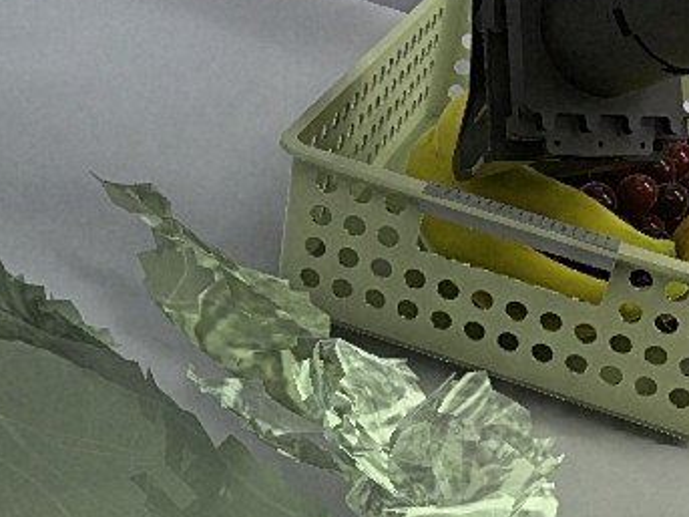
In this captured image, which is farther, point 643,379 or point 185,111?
point 185,111

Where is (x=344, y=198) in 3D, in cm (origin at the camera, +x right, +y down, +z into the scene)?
(0.0, -2.5, 60.1)

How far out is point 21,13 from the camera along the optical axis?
0.904m

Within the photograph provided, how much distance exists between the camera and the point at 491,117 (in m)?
0.581

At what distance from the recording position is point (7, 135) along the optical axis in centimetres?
74.7

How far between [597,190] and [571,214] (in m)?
0.089

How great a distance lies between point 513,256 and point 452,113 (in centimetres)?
10.9

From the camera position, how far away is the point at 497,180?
24.98 inches

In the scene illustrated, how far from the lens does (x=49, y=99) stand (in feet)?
2.614

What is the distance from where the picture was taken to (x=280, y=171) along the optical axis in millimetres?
771

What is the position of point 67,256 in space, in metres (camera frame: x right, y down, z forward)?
(-0.122, -0.001, 0.651)

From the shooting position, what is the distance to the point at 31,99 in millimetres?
792

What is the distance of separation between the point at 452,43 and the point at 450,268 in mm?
281

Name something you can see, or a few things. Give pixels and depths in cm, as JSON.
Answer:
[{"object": "light green plastic basket", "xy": [334, 262], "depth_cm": 61.7}]

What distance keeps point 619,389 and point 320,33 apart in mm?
447

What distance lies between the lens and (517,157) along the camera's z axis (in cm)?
58.3

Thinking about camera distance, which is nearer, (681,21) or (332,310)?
(681,21)

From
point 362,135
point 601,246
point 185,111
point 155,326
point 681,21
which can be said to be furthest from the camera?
point 185,111
